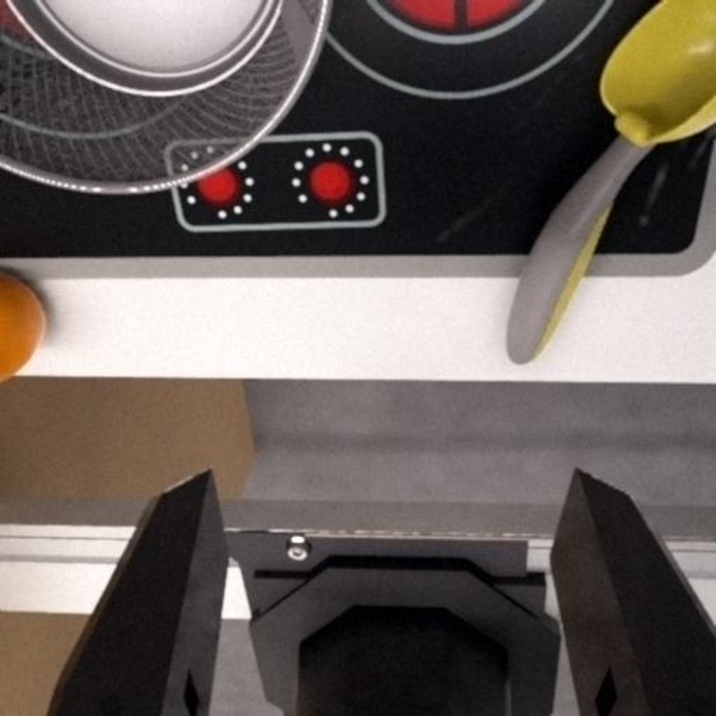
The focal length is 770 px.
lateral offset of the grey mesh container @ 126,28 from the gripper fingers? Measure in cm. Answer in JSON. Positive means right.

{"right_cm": -7.7}

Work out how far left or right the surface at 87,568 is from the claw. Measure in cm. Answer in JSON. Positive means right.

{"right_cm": -14.2}

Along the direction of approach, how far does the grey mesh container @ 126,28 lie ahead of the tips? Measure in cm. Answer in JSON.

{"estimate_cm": 16.6}

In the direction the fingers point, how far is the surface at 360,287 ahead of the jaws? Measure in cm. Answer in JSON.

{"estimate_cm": 15.3}

